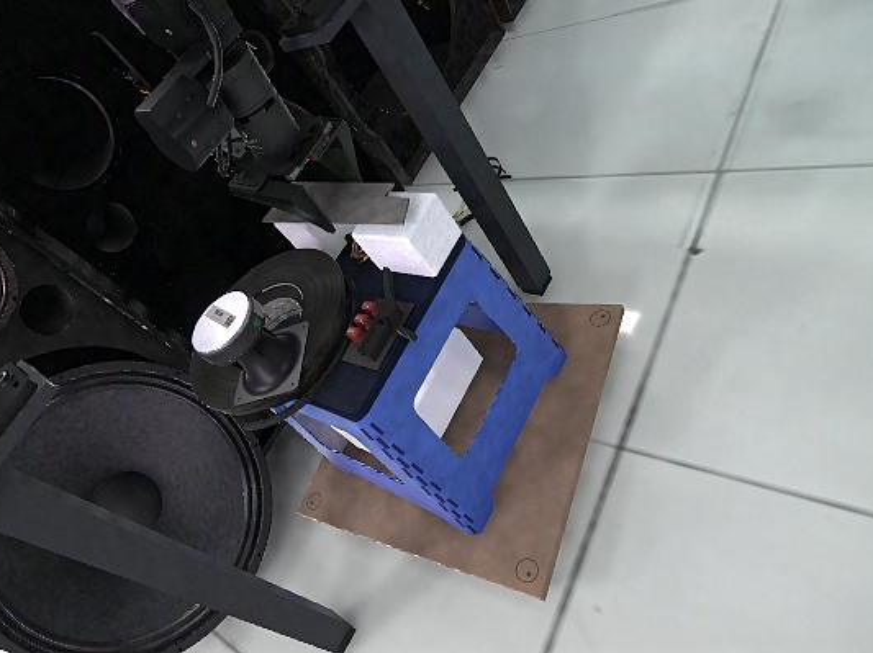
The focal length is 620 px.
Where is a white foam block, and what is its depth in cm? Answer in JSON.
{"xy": [433, 233], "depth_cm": 65.1}
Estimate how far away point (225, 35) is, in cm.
55.3
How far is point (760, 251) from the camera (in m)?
0.866
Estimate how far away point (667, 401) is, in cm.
81.7
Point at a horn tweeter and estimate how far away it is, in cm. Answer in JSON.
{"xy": [243, 323], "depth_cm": 60.8}
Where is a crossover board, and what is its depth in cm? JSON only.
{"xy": [380, 337], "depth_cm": 63.7}
